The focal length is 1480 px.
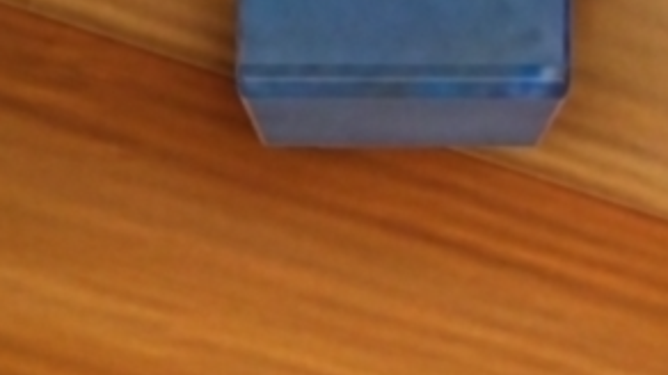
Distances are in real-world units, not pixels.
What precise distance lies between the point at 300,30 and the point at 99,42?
0.03 m

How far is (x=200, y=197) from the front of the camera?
161mm

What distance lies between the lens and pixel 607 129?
0.15m

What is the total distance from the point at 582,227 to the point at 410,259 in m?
0.02

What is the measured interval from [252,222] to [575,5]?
0.04 meters

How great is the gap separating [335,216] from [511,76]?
0.04 meters

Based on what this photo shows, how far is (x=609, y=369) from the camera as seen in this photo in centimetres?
17.5

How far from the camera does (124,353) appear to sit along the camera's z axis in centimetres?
17.6

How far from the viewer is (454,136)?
5.79 inches

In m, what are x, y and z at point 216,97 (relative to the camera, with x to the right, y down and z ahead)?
(-0.012, -0.009, 0.153)

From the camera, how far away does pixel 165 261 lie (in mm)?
167

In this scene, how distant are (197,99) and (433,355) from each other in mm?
44

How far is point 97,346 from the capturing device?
175 mm

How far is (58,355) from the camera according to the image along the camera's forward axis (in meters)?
0.18

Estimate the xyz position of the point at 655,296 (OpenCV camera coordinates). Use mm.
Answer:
(37, 12, 168)

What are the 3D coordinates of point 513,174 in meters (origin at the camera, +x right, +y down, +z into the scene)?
(0.019, -0.001, 0.158)

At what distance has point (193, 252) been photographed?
0.17 m
